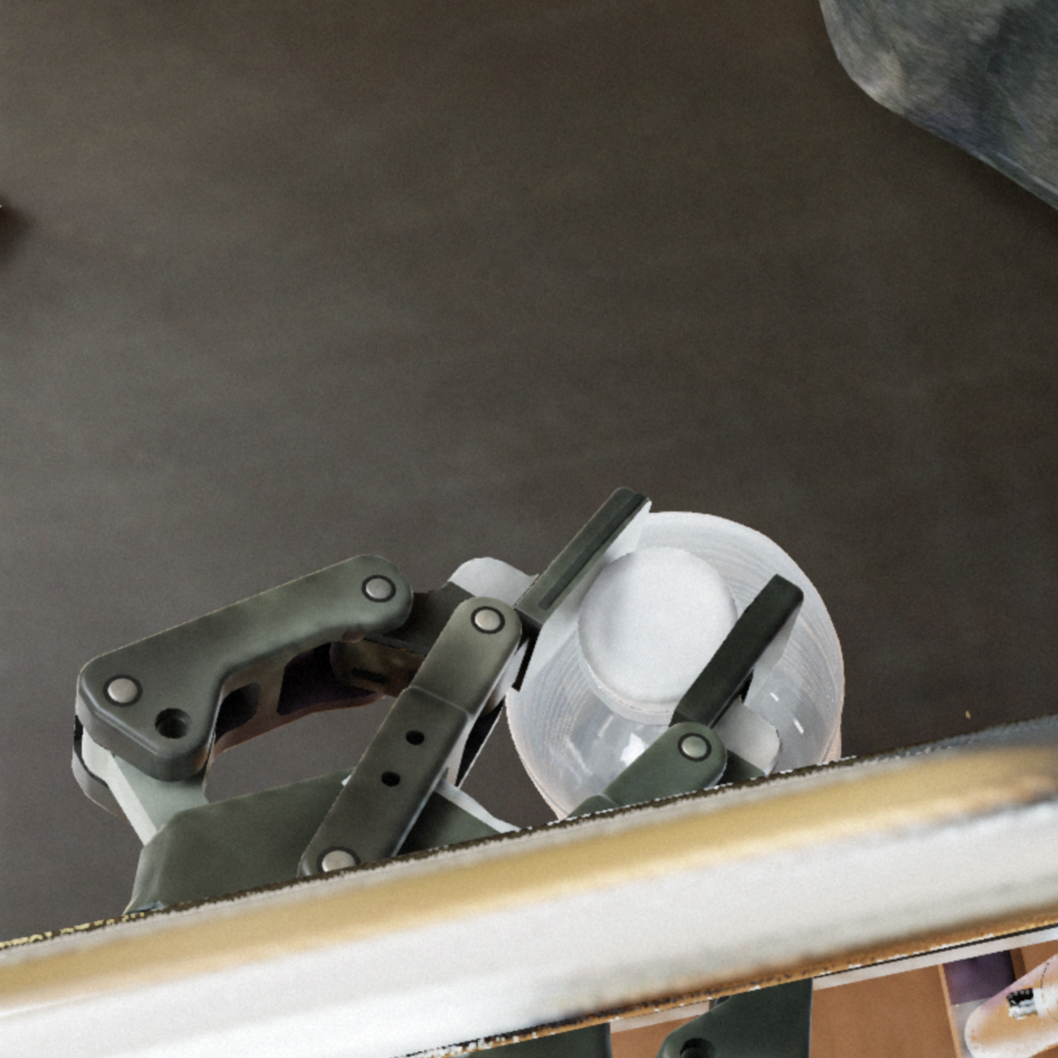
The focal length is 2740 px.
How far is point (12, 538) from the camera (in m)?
0.712
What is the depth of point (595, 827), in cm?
27.0
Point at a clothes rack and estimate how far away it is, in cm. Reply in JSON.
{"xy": [771, 850], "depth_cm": 26.5}
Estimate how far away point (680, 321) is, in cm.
72.0
